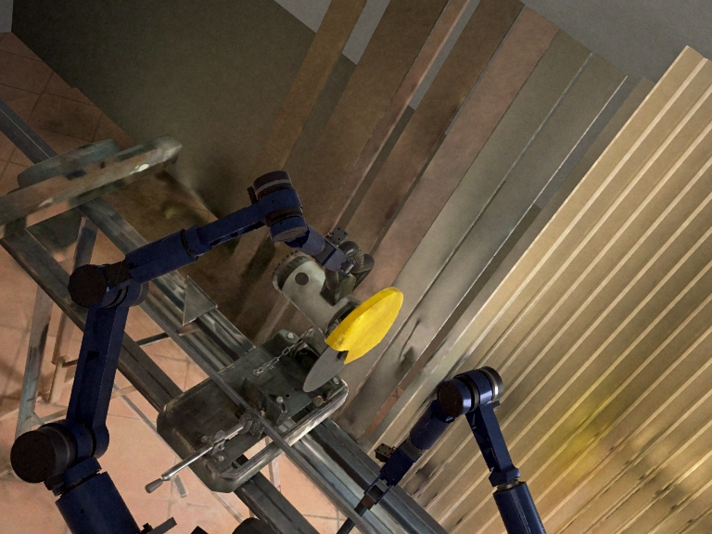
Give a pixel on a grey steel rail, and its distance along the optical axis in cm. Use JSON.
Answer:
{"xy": [31, 262], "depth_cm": 184.1}

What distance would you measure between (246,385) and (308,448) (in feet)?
4.120

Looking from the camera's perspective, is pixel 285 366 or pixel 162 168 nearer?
pixel 285 366

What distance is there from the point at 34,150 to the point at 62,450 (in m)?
1.226

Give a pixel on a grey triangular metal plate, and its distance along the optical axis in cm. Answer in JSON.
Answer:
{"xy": [203, 305], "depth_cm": 195.0}

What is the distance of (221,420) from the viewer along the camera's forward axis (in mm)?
1655

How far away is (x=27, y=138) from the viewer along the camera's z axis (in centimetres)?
215.1

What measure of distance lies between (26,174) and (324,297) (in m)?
0.928

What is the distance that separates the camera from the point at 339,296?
5.288 feet

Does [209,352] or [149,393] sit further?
[209,352]

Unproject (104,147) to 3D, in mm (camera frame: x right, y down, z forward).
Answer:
(-742, -351, 2146)

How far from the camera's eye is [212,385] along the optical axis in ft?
5.624

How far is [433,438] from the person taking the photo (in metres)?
1.246

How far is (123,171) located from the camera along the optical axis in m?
2.097

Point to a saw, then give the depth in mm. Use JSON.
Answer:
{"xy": [342, 315], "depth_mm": 1609}

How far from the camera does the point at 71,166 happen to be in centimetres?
204.5

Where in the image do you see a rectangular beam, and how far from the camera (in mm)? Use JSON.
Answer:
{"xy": [80, 184], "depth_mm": 1974}

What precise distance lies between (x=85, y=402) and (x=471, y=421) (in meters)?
0.681

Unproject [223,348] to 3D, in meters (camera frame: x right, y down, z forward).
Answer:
(-0.345, 0.212, 1.898)

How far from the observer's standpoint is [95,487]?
120.5cm
